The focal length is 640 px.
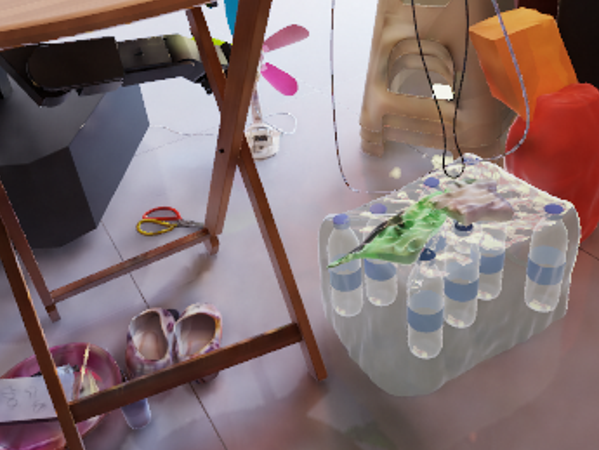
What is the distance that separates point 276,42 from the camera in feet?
5.094

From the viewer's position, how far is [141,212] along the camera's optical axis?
147.9 cm

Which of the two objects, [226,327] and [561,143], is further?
[226,327]

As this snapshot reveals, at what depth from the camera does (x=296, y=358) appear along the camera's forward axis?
1.082 meters

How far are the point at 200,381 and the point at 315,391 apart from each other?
0.188 m

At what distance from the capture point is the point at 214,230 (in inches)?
48.00

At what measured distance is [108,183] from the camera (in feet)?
4.758

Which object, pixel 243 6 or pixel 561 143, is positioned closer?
pixel 243 6

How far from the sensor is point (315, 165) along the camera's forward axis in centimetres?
156.9

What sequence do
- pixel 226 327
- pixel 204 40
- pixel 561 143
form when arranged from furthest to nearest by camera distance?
pixel 226 327 > pixel 561 143 > pixel 204 40

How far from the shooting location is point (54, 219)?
129.7 cm

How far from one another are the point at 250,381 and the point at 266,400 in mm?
48

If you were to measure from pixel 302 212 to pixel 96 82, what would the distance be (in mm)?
528

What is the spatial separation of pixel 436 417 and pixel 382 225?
29.3 centimetres

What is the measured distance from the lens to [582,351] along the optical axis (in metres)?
1.042

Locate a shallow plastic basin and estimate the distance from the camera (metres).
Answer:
(33,449), 0.980 metres

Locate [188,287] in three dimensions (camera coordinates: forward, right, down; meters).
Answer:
(1.251, -0.221, 0.121)

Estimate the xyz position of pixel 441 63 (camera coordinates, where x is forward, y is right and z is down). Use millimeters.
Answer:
(1381, 306, -352)
